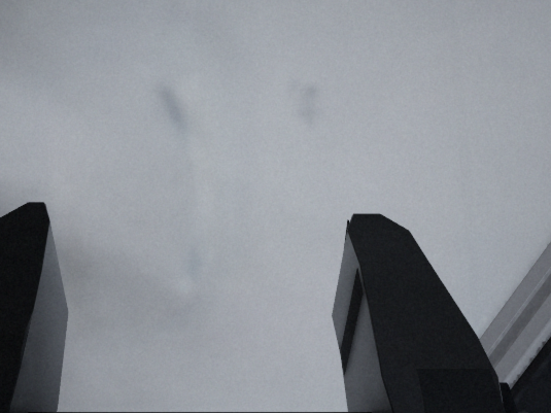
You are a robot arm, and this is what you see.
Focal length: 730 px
how far till the fingertips are even with pixel (233,48)
Answer in cm. Roughly is fine.
7 cm

Are my fingertips within 20 cm of pixel (191,21)? (Y/N)
Y

